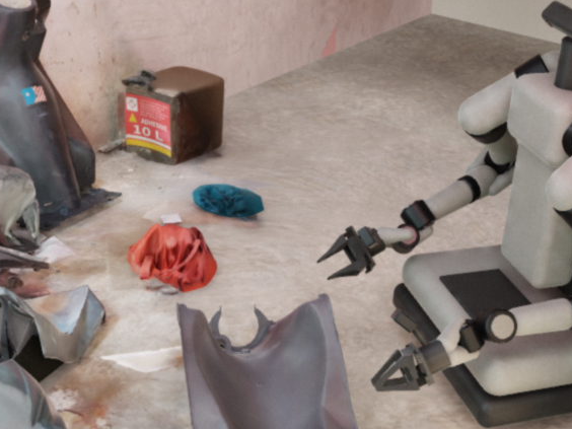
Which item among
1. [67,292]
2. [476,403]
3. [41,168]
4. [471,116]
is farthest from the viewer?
[41,168]

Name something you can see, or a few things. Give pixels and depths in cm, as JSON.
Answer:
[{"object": "dark grey curved panel", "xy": [0, 37], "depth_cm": 253.3}]

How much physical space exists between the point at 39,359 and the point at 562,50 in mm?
1213

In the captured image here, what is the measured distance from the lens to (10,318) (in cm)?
190.4

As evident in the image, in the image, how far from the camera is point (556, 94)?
1802mm

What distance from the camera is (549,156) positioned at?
180.8cm

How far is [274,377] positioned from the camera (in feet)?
6.363

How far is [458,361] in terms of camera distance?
176.3 centimetres

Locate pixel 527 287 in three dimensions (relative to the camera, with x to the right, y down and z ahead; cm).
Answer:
(52.9, 15.9, 208.1)

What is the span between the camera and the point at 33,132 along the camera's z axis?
8.576 feet

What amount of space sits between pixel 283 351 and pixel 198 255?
0.493 metres

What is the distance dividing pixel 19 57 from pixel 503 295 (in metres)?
1.409

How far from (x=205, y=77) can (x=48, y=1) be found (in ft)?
1.941

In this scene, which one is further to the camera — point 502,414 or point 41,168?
point 41,168

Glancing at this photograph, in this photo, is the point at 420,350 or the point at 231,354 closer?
the point at 420,350

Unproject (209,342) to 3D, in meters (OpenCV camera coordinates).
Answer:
(-0.153, 0.255, 1.924)

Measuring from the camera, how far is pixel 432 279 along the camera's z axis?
2103 millimetres

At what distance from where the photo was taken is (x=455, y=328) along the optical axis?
1778 millimetres
